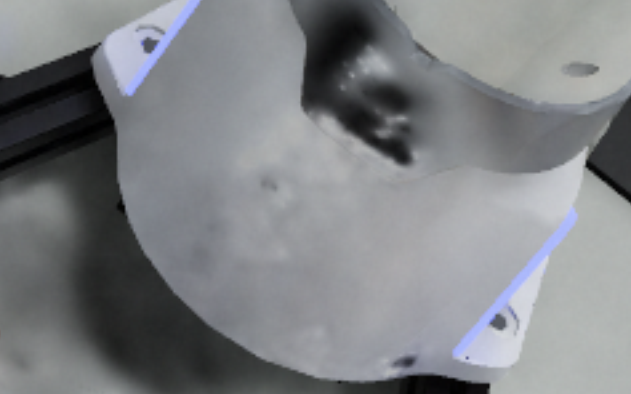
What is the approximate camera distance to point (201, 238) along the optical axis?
2.388ft

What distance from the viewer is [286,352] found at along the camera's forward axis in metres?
0.738

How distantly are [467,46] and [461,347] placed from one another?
0.154 meters

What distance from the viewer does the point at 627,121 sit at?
3.138ft

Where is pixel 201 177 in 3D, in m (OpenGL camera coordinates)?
(-0.038, 0.007, -0.725)

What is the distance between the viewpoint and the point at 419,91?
0.661 metres

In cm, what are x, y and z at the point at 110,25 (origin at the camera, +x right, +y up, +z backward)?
(-8.0, 6.7, -85.0)

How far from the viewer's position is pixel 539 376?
0.846 meters

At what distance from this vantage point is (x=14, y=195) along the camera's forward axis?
2.560 ft

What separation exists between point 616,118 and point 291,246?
282mm

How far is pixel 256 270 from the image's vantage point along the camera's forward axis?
0.723 meters

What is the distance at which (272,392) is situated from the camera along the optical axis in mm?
782

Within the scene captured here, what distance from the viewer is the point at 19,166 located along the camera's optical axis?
2.555 ft

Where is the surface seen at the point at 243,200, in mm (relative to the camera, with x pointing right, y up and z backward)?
(-24, -1, -715)

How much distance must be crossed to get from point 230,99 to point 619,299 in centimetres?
24.6

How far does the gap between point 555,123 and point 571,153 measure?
29 millimetres
